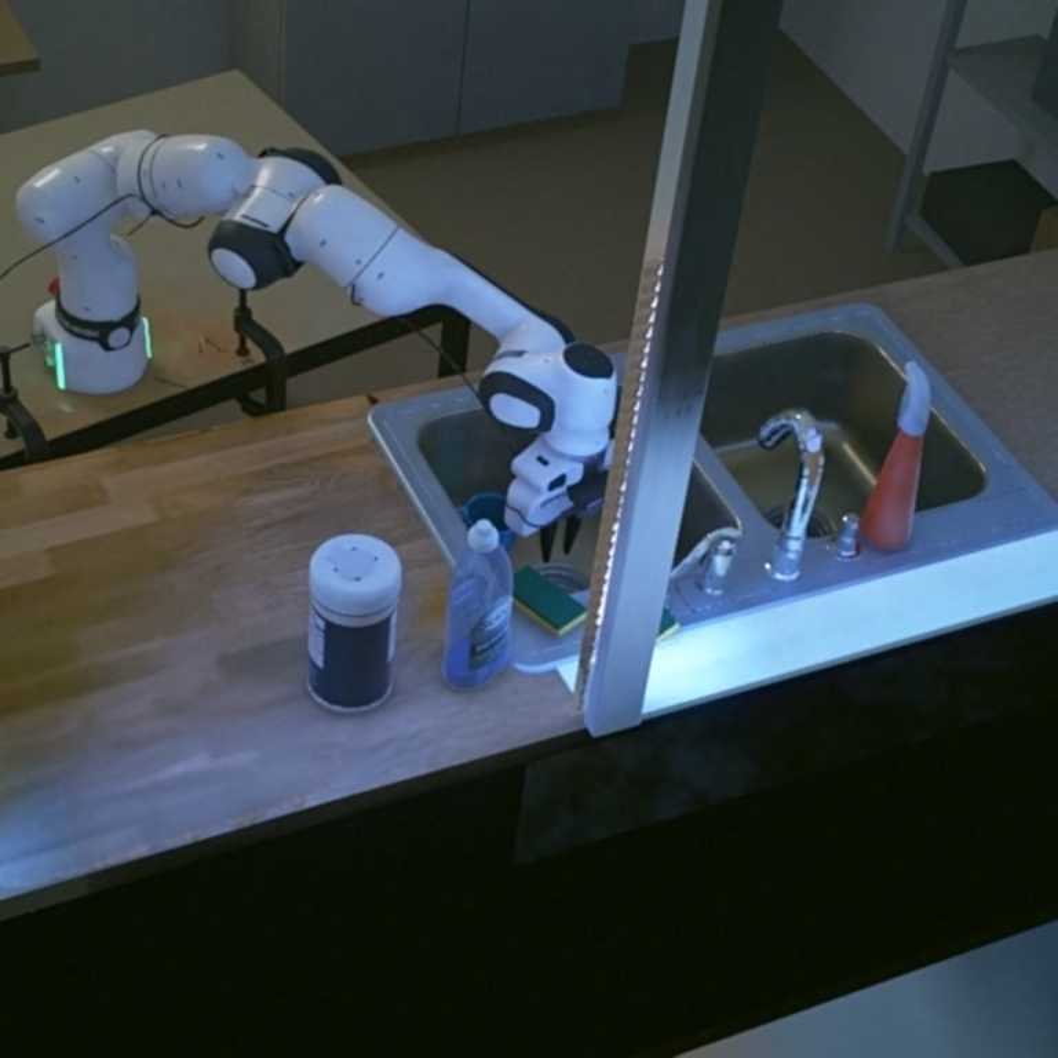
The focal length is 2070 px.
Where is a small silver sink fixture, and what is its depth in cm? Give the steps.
Location: (849, 547)
Endpoints: (843, 516), (843, 561)
Span in the image = 561 - 516 = 45 px
Real span ~ 6.3 cm
Depth = focal length * real span / span in the image = 2070 * 6.3 / 45 = 289.8 cm
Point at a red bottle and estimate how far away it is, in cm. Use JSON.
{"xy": [890, 522], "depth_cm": 276.8}
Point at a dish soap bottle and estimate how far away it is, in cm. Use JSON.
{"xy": [466, 619], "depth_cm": 245.4}
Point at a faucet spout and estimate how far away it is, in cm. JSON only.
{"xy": [772, 436], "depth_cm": 268.8}
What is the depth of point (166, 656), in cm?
253.8
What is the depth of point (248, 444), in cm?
283.9
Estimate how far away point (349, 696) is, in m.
2.48
